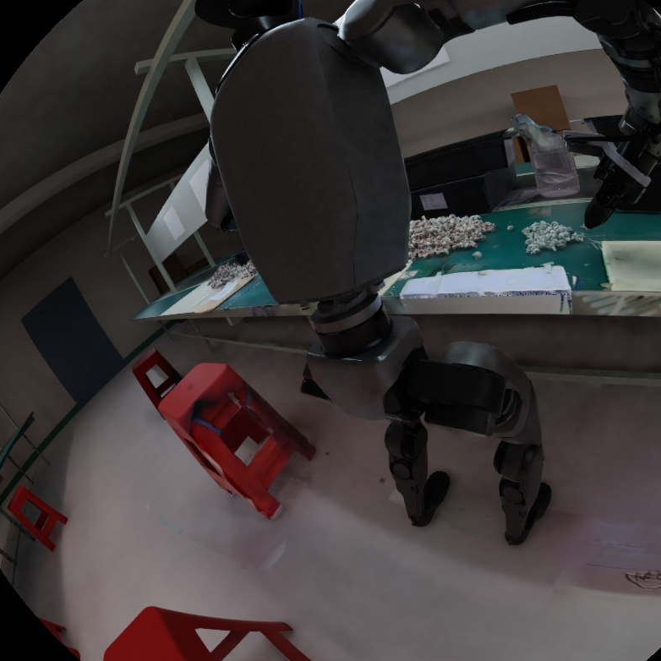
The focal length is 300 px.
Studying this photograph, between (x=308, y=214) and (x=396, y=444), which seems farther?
(x=396, y=444)

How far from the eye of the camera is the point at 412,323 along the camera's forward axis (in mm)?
341

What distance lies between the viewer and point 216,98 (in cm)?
25.9

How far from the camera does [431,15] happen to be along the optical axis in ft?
0.401

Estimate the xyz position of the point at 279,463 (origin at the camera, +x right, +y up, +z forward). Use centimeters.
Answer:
(-21.0, -52.1, 109.0)

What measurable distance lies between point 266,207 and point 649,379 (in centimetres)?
103.9

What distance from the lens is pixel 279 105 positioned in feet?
0.655

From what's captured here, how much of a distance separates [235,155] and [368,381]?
0.279 metres

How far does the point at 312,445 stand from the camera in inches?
49.42

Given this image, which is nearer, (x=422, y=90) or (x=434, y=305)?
(x=434, y=305)

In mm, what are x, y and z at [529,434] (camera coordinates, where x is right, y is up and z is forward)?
(321, -173, 391)

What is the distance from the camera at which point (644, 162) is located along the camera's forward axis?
150mm

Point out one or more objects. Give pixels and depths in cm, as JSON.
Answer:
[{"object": "clear bottle", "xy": [554, 169], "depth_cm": 48.5}, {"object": "red plastic stool", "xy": [254, 425], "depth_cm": 142.7}, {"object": "black bin", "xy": [496, 151], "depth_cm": 52.9}]

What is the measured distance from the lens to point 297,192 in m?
0.232

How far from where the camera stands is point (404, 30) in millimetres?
145

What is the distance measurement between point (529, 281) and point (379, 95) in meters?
0.267

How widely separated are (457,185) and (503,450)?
1.955ft

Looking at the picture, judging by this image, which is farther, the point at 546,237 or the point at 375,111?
the point at 546,237
